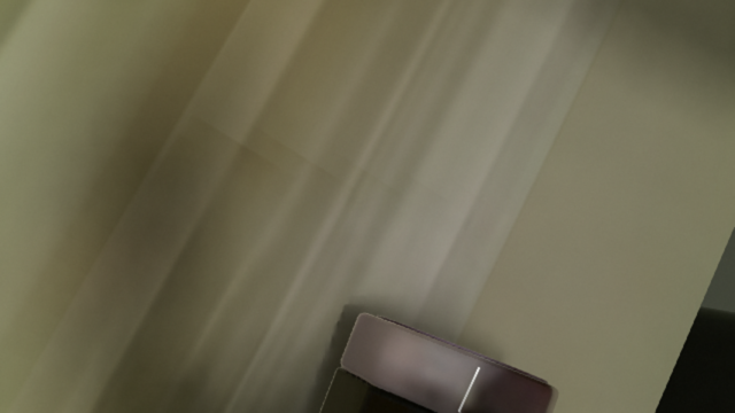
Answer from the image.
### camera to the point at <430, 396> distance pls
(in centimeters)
24.7 cm

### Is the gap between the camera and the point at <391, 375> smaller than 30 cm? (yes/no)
Yes

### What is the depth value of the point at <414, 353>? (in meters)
0.252 m

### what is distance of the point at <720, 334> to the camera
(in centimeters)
44.5 cm

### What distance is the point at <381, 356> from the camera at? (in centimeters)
25.6 cm

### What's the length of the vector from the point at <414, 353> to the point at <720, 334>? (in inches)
10.4 in

